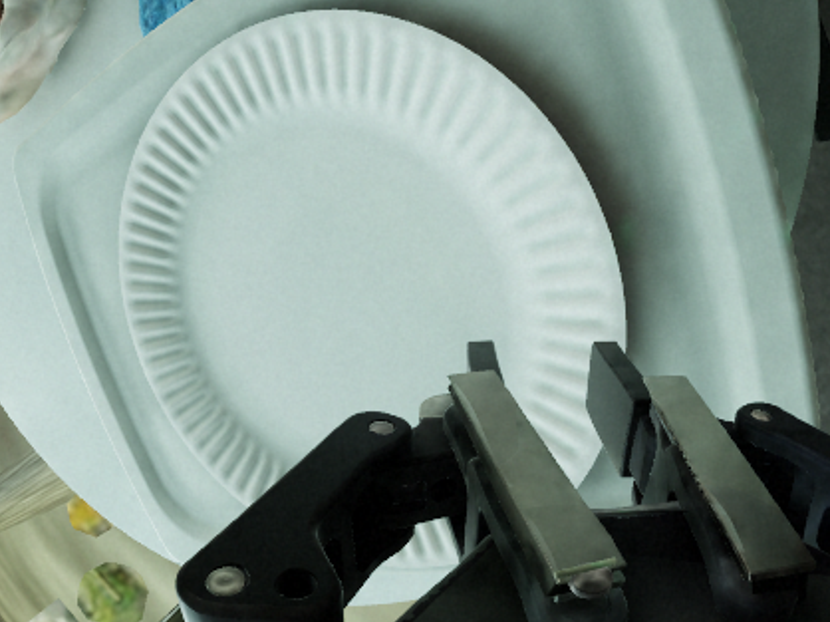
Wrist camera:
Question: How far ahead of your fingertips is the point at [539, 305], counting only the way the gripper faces in mm?
Answer: 40 mm

Question: Is the gap between the fingertips and the point at [765, 277] smaller than 39 mm? (Y/N)
Answer: N

Question: Quick one: in the hand's frame, is the point at [539, 305] up or down from the tool line, and how far in mm?
Answer: up: 6 mm

